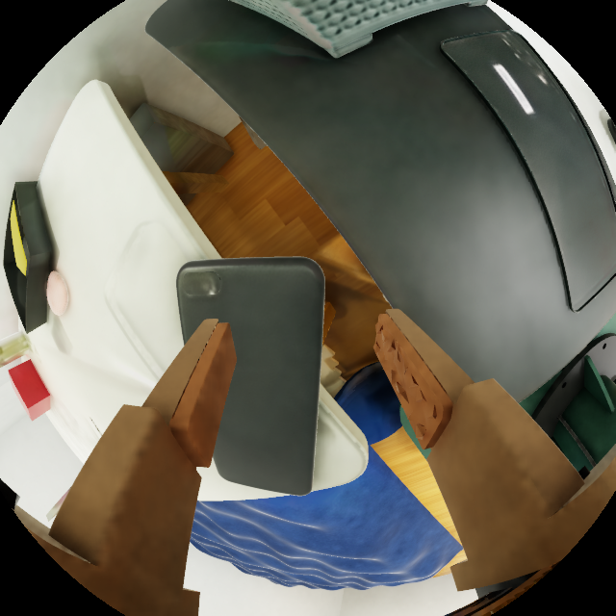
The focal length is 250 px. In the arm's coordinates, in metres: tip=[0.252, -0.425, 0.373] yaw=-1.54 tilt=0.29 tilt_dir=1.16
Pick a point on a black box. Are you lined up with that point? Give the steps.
Black box: pixel (35, 275)
Going straight down, the gripper lands at: (349, 245)
Offset right in the picture ≈ -0.299 m
Offset up in the picture ≈ 0.026 m (measured in the arm's xy plane; from this camera angle, the point appears below the landing spot)
Picture right, in the arm's axes = (cos(yaw), sin(yaw)) = (cos(-1.54), sin(-1.54)) = (0.031, -1.000)
Picture up, in the arm's axes = (-sin(yaw), cos(yaw)) = (1.000, 0.031)
Move = offset right · picture right + offset up · picture up = -0.299 · (0.031, -1.000) + 0.026 · (1.000, 0.031) = (0.017, 0.300) m
Target = tip + move = (0.252, -0.425) + (0.017, 0.300) = (0.269, -0.125) m
Length of the move = √(0.017² + 0.300²) = 0.300 m
Lined up (within 0.02 m)? 0.300 ≥ 0.02, so no
